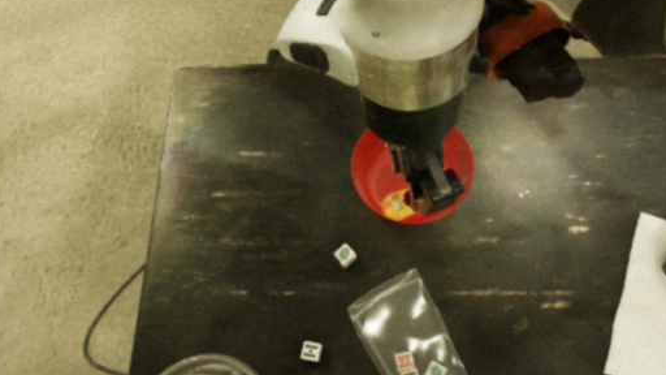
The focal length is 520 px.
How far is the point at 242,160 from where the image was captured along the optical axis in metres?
0.58

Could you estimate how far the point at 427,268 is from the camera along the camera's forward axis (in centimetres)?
51.7

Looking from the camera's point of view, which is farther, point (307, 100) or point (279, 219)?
point (307, 100)

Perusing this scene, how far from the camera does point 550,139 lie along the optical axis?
1.815 feet

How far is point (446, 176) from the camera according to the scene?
1.307 ft

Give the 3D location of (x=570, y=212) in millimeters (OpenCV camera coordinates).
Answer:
(243, 26, 523)

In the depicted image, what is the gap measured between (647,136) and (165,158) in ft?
1.71

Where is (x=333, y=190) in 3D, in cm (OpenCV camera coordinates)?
(0.1, 0.3, 55.6)

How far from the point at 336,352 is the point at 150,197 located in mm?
622

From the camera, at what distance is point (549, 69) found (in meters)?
0.33

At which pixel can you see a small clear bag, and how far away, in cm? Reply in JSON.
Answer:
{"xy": [389, 327], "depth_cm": 48.5}

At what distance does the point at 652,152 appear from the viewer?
53.7 cm

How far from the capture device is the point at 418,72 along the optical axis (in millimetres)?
305

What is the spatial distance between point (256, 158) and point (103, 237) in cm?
53.4

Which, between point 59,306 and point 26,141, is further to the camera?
point 26,141

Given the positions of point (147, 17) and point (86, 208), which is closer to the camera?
point (86, 208)

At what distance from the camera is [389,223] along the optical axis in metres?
0.54

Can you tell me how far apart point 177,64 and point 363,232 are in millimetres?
728
